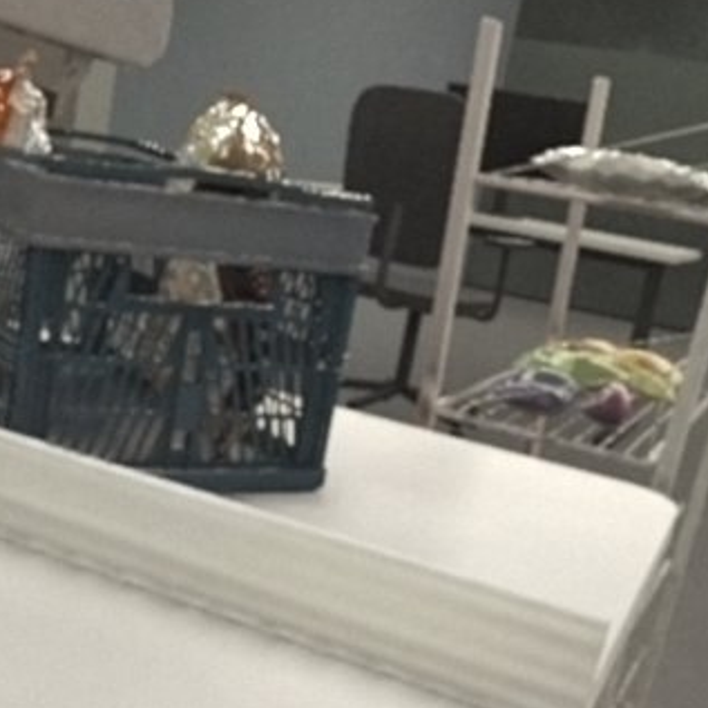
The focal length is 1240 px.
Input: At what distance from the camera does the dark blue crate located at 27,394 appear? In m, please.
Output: 0.577m
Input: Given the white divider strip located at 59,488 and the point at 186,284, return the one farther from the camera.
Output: The point at 186,284
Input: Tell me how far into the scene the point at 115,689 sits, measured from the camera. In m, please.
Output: 0.414m
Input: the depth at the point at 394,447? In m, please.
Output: 0.844m
